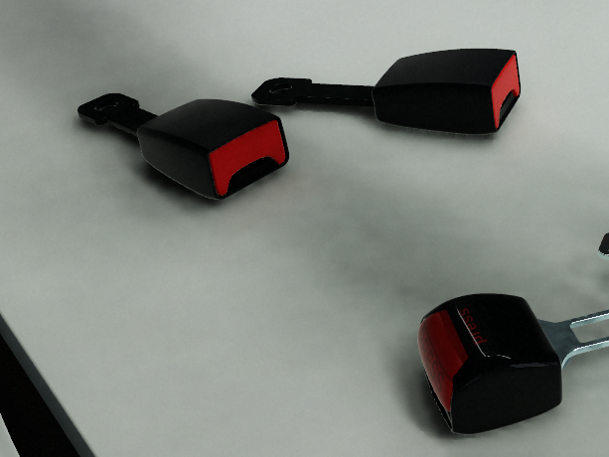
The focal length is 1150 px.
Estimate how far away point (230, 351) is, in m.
0.488
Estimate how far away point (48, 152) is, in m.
0.660
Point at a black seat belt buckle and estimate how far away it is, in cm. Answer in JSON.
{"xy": [421, 101], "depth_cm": 62.8}
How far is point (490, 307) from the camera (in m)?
0.448
